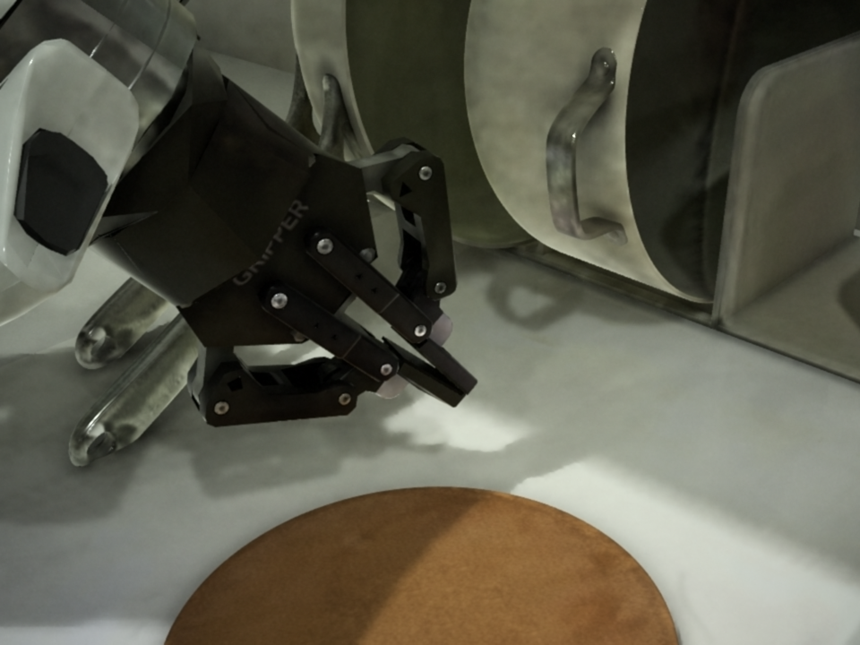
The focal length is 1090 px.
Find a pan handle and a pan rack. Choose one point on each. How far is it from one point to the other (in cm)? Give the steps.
Pan handle: at (116, 322), depth: about 57.0 cm
Pan rack: at (786, 127), depth: about 61.3 cm
Difference across the image: about 37.6 cm
Depth difference = 61.3 - 57.0 = 4.3 cm
Distance = sqrt(difference across the image^2 + depth difference^2) = sqrt(37.6^2 + 4.3^2) = 37.8 cm
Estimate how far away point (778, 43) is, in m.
0.734
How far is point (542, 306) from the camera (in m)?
0.648
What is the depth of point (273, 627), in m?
0.395
